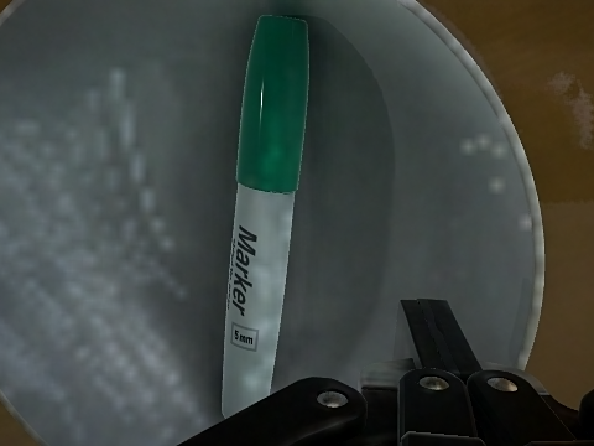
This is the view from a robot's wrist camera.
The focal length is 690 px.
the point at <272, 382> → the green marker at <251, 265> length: 6 cm.
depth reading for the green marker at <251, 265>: 23 cm.
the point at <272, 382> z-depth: 26 cm.
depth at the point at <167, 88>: 25 cm.
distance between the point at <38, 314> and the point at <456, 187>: 15 cm.
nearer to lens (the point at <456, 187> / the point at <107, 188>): The point at <456, 187>.
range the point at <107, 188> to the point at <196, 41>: 7 cm.
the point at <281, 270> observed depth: 23 cm.
